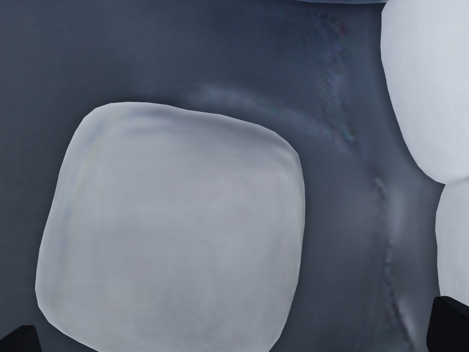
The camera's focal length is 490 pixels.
Query: Compute the lateral displacement of pixel (150, 165) from the center of the fingertips.
A. 0.024m to the left B. 0.024m to the right
Result: A
Query: What direction, left or right, puts the gripper in line with pixel (63, 293)?
A. right B. left
Result: B
Query: What's the fingertip-to-target distance if the target is pixel (192, 292)?
A. 0.027m B. 0.018m C. 0.040m
Result: C
Query: How far does the arm still need to advance before the fingertips are even with pixel (150, 165)?
A. 0.038m B. 0.055m C. 0.026m D. 0.081m
Result: B
Query: how far forward must the claw go to be level with pixel (63, 293)
A. 0.021m B. 0.012m C. 0.007m D. 0.037m
Result: D
